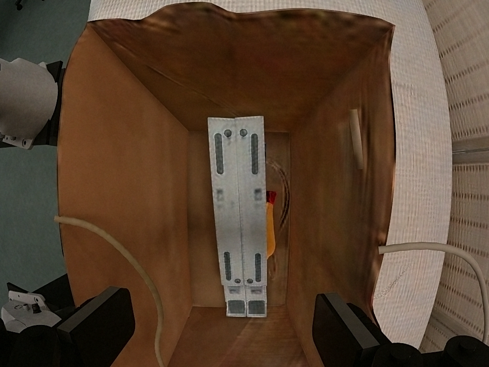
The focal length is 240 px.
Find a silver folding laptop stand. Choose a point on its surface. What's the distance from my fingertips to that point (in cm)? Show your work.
Where the fingertips would meet: pixel (220, 315), depth ≈ 8.2 cm
Silver folding laptop stand: pixel (249, 245), depth ≈ 28.9 cm
Forward = object depth − fingertip depth = 28.9 − 8.2 = 20.7 cm
Right of the fingertips ≈ 1.5 cm
Down from the fingertips ≈ 2.5 cm
Distance = √(forward² + right² + down²) = √(20.7² + 1.5² + 2.5²) = 20.9 cm
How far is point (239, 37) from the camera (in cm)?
10.2
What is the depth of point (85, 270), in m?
0.096
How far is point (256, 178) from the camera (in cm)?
26.7
